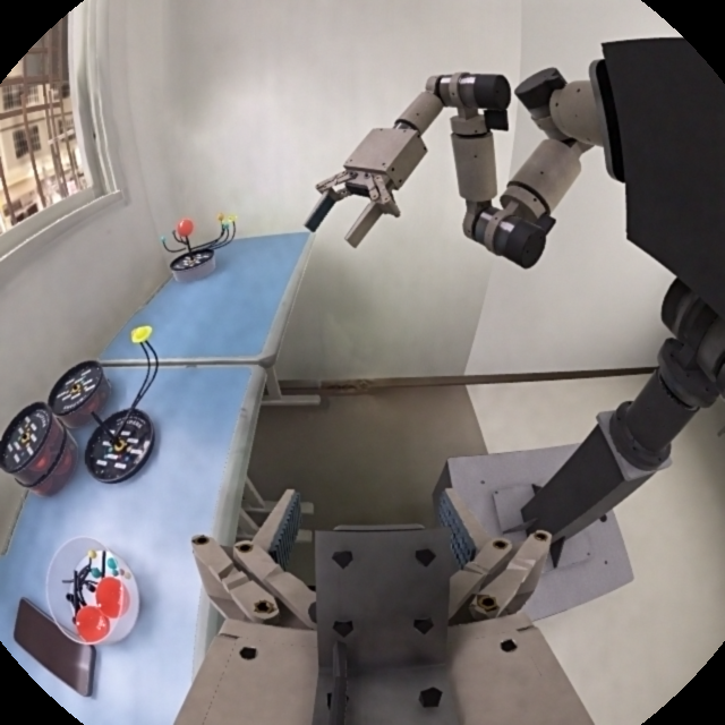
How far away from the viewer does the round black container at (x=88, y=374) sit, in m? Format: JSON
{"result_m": 0.403}
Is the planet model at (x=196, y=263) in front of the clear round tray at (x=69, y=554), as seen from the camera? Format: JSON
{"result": false}
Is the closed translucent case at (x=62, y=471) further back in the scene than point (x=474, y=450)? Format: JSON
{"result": false}
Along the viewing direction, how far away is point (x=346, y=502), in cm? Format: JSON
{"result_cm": 104.3}
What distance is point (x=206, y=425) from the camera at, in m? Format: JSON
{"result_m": 0.387}
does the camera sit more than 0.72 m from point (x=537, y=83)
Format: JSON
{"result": false}
